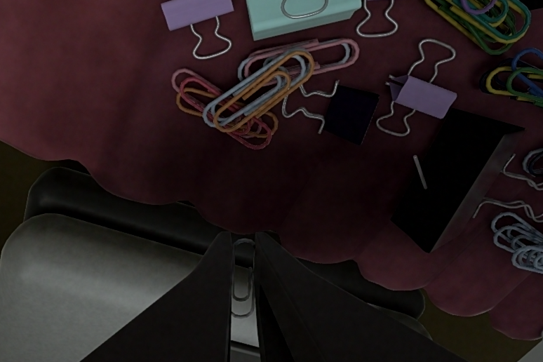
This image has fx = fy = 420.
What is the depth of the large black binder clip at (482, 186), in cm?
12.1
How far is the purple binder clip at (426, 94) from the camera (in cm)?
10.7
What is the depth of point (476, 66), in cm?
11.4
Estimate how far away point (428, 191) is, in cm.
12.2
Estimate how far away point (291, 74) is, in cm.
10.9
